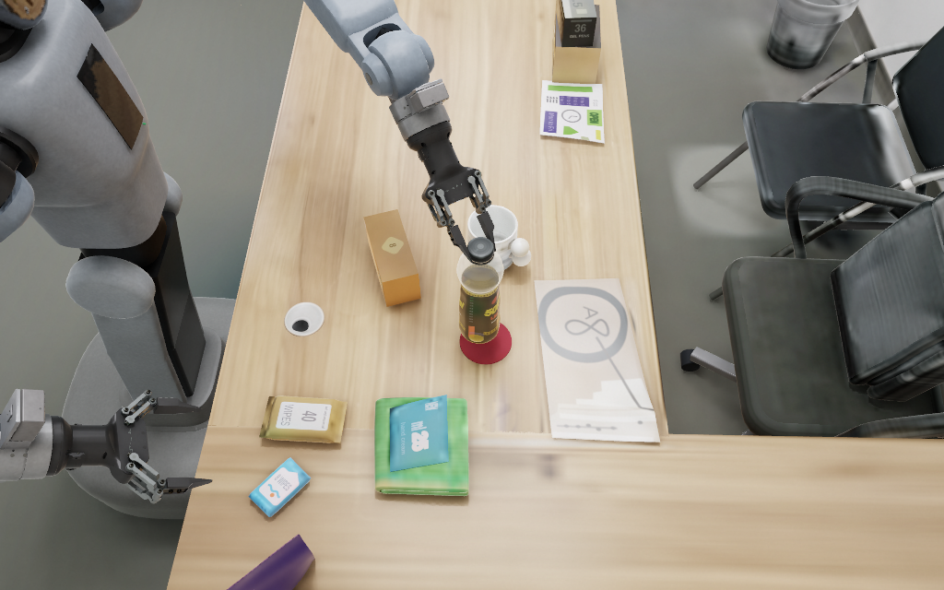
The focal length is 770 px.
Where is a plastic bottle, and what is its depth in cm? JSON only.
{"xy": [481, 306], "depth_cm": 122.4}
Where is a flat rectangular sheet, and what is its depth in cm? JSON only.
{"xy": [591, 349], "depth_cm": 134.8}
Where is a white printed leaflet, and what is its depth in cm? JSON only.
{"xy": [565, 103], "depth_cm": 169.0}
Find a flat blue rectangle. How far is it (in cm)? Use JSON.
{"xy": [421, 440], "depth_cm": 122.3}
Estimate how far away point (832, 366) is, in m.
1.708
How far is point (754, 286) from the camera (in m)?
1.827
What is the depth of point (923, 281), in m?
1.541
